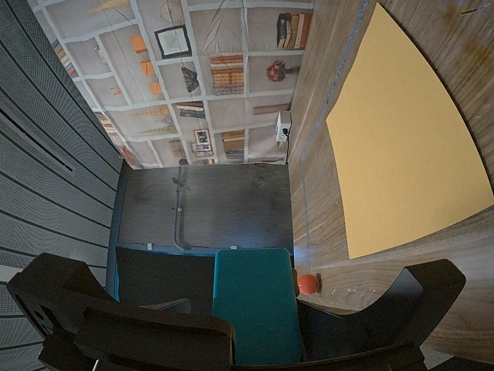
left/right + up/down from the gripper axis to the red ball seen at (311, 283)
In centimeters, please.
16.2cm to the right and 28.9cm down
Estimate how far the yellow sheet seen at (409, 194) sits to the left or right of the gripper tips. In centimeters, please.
19.0cm to the right
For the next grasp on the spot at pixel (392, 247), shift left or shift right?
right
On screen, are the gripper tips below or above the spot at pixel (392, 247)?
below
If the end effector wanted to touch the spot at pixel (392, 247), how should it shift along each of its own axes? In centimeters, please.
19.0cm to the right, 3.6cm down and 10.1cm forward
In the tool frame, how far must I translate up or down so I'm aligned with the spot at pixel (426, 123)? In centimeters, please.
12.2cm up
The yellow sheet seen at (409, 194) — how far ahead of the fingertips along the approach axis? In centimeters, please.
9.9cm
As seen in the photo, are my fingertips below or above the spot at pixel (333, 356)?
above
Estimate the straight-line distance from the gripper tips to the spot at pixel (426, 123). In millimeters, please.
244mm
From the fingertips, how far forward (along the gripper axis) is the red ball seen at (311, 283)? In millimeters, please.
300mm
